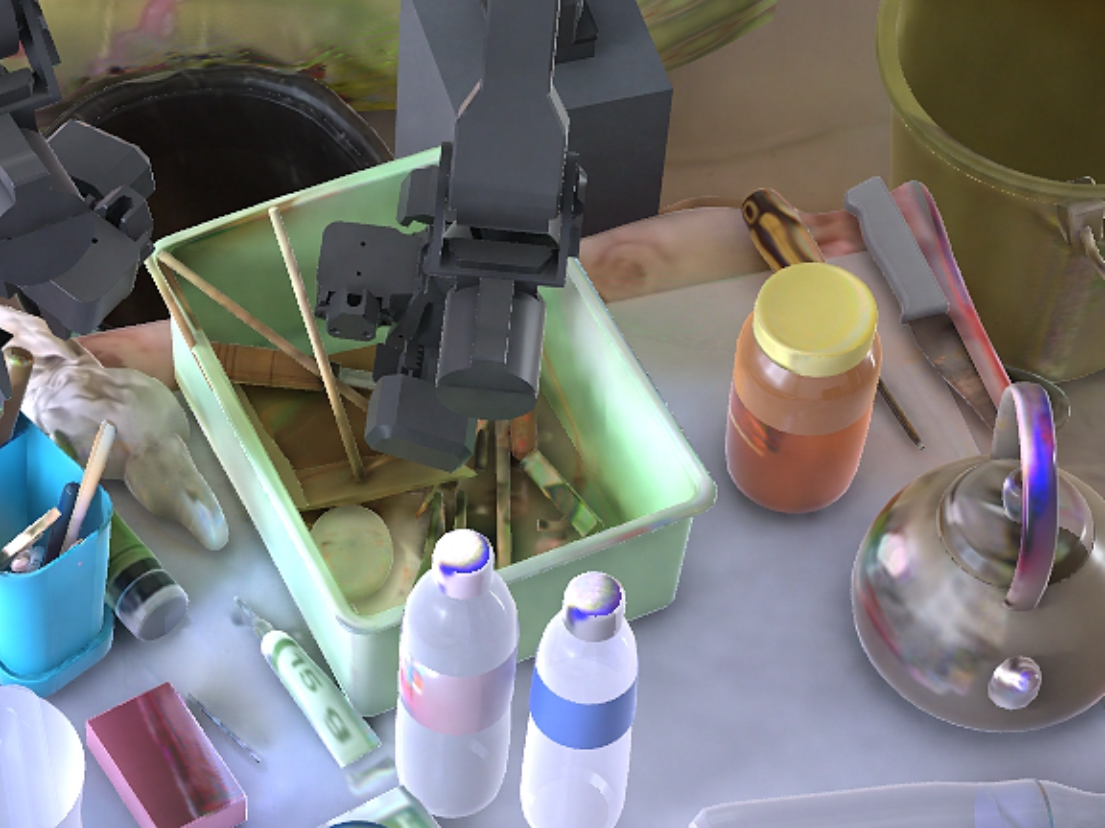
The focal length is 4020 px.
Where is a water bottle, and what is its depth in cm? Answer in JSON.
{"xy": [476, 616], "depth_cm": 214.0}
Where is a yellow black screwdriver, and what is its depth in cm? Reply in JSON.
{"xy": [783, 232], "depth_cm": 251.4}
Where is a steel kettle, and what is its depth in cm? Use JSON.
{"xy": [1042, 666], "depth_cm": 227.6}
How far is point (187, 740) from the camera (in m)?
2.288
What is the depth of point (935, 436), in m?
2.461
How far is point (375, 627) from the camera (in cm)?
223.0
